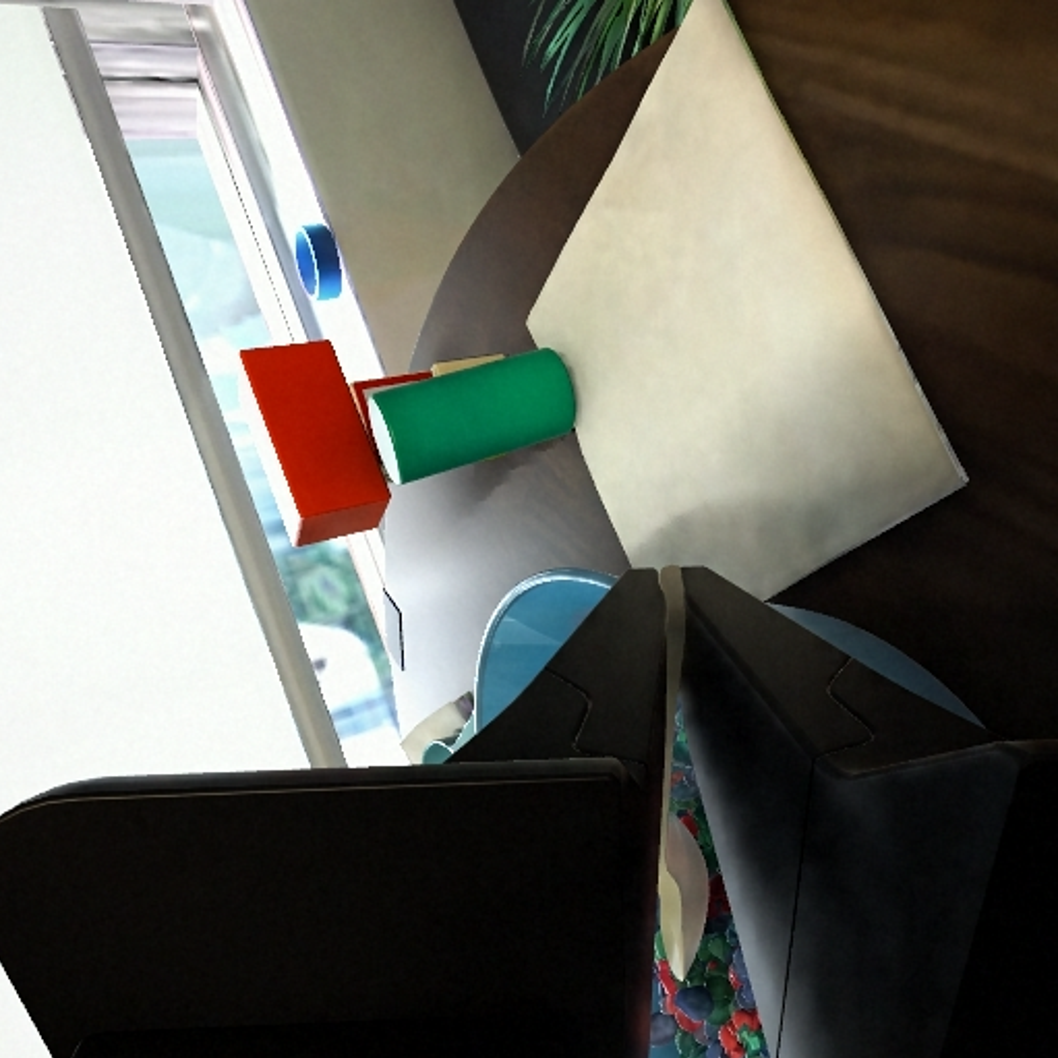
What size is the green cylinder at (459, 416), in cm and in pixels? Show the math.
Actual span: about 6.4 cm
Edges: (376, 442), (571, 382)
Span in the image = sqrt((571 - 376)^2 + (442 - 382)^2) = 204 px
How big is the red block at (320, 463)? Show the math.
Actual span: about 6.5 cm
Edges: (277, 345), (347, 535)
Span in the image = sqrt((347 - 277)^2 + (535 - 345)^2) = 202 px
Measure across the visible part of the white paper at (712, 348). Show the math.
Actual span: about 12.1 cm
Edges: (615, 156), (822, 566)
Span in the image = sqrt((822 - 615)^2 + (566 - 156)^2) = 459 px
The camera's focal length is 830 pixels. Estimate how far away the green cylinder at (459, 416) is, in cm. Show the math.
Depth = focal length * actual span / span in the image = 830 * 6.4 / 204 = 26.0 cm
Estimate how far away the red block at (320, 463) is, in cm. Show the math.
Depth = focal length * actual span / span in the image = 830 * 6.5 / 202 = 26.7 cm
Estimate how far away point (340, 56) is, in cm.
111.0
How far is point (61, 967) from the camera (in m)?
0.039
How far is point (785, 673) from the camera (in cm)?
7.3
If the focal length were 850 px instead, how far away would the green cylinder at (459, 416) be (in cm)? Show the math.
Depth = focal length * actual span / span in the image = 850 * 6.4 / 204 = 26.7 cm
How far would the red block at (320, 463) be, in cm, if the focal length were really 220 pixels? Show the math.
Depth = focal length * actual span / span in the image = 220 * 6.5 / 202 = 7.1 cm
